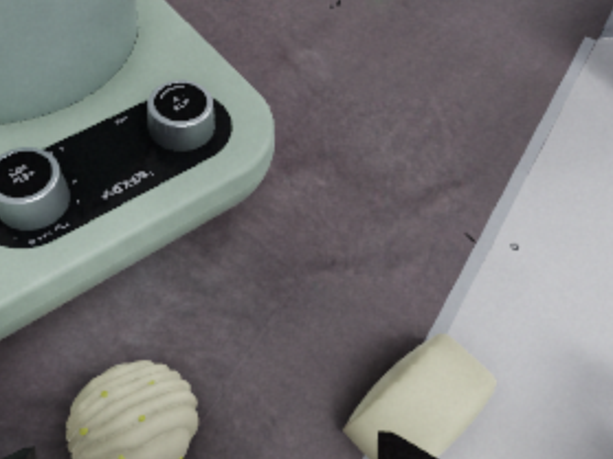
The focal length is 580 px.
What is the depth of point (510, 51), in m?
0.42
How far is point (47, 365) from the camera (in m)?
0.29
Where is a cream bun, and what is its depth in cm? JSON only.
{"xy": [137, 427], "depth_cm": 24.3}
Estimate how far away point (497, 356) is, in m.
0.30
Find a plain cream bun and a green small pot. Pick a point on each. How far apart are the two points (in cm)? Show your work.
Plain cream bun: pixel (433, 385), depth ≈ 24.7 cm
Green small pot: pixel (77, 1), depth ≈ 26.0 cm
Gap in the image plane ≈ 23.1 cm
Depth gap = 26.0 − 24.7 = 1.3 cm
Straight-line distance = √(gap in the image plane² + depth gap²) = √(23.1² + 1.3²) = 23.1 cm
